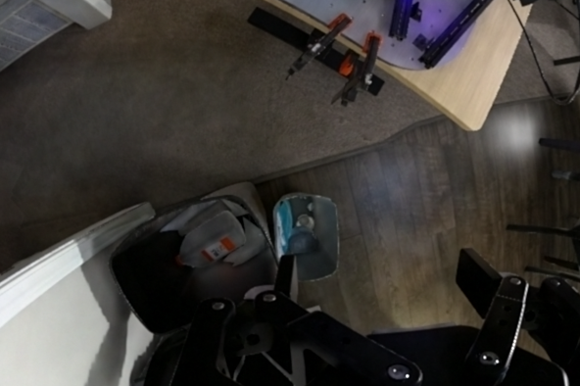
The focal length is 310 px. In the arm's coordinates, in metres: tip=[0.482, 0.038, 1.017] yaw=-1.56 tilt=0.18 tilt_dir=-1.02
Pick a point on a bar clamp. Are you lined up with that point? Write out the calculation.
Bar clamp: at (346, 21)
Going straight down, the gripper lands at: (285, 160)
Gap right in the picture ~ 0.058 m
Gap up in the picture ~ 0.258 m
Picture right, in the arm's axes = (cos(yaw), sin(yaw)) = (cos(-1.56), sin(-1.56)) = (0.011, -1.000)
Picture up, in the arm's axes = (-sin(yaw), cos(yaw)) = (1.000, 0.011)
Move = gap right * picture right + gap up * picture up = 0.058 * (0.011, -1.000) + 0.258 * (1.000, 0.011) = (0.259, -0.055) m
Target = tip + move = (0.482, 0.038) + (0.259, -0.055) = (0.741, -0.017) m
Distance to move = sqrt(0.259**2 + (-0.055)**2) = 0.265 m
Lined up (within 0.02 m)? 0.265 >= 0.02, so no
